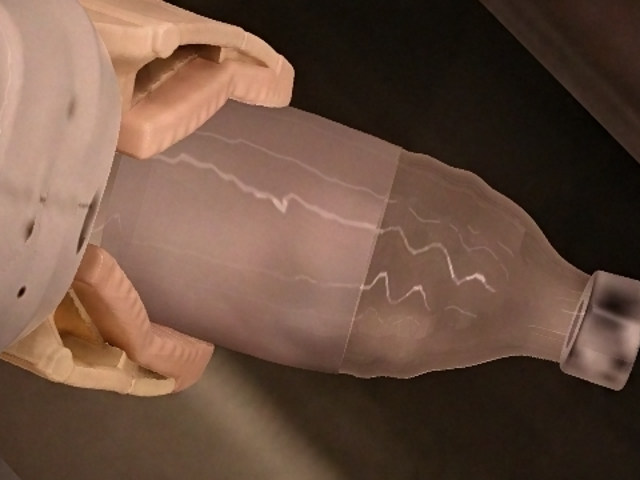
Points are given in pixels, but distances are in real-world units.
Based on this photo, what's the distance between point (64, 444) and point (514, 160)? No need to be exact.
Answer: roughly 0.19m
Tell me the distance from the viewpoint to point (55, 352). No need to be exact.
Answer: roughly 0.81m
Is the camera closer to point (64, 444) than to point (83, 146)? Yes or no?
Answer: no
distance from camera to point (622, 67)? No need to be exact.
Answer: roughly 0.90m
distance camera point (499, 139)
No need to be exact.
Answer: roughly 1.18m
If you measured straight from point (72, 475) to point (83, 146) with a ruler, what would you get? No need to be exact.
Answer: roughly 0.41m
